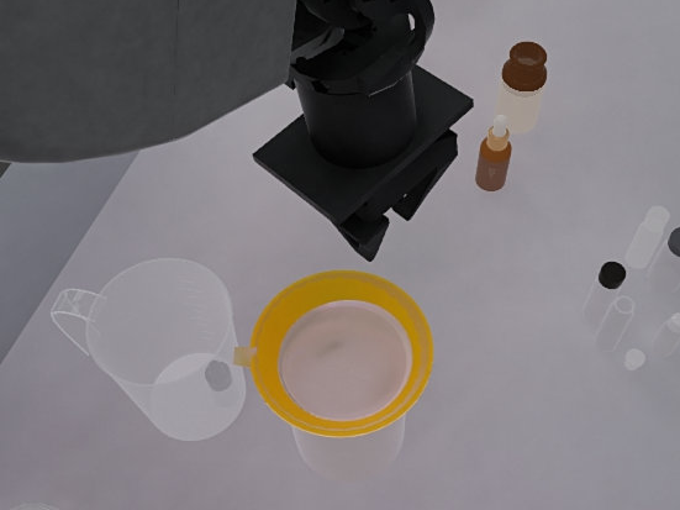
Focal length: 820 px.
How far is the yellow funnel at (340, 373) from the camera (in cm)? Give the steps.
Actual size ≈ 11.0 cm
Edges: (281, 418), (423, 313)
Size in the image = √((423 − 281)² + (418 − 313)²) = 177 px
Distance from the camera = focal length × actual size ÷ size in the image = 820 × 11.0 ÷ 177 = 51.0 cm
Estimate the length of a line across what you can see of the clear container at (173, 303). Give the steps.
Actual size ≈ 9.3 cm
Edges: (118, 385), (223, 282)
Size in the image = √((223 − 118)² + (385 − 282)²) = 147 px
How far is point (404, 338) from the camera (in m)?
0.53
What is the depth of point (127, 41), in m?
0.24
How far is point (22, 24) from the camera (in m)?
0.22
